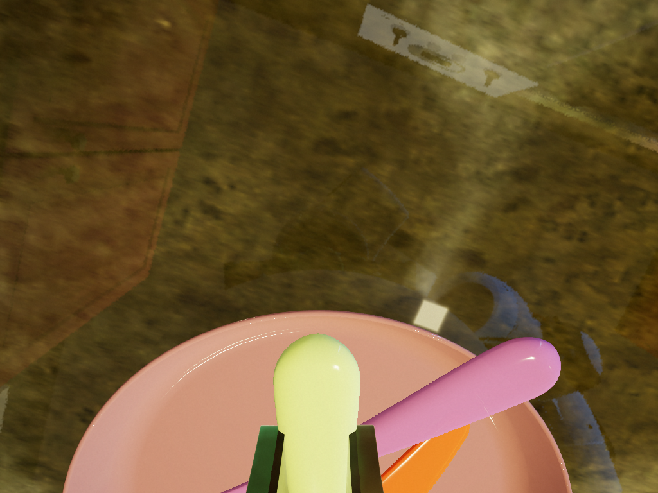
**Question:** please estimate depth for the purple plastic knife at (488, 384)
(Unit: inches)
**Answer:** 5.4 inches

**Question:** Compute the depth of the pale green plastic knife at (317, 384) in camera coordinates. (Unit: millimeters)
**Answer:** 109 millimeters

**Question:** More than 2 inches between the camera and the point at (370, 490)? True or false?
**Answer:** true

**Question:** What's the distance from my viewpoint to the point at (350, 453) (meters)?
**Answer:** 0.108 meters

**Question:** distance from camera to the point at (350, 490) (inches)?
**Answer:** 4.0 inches

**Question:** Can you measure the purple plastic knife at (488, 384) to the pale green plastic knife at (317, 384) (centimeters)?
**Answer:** 6.0 centimeters

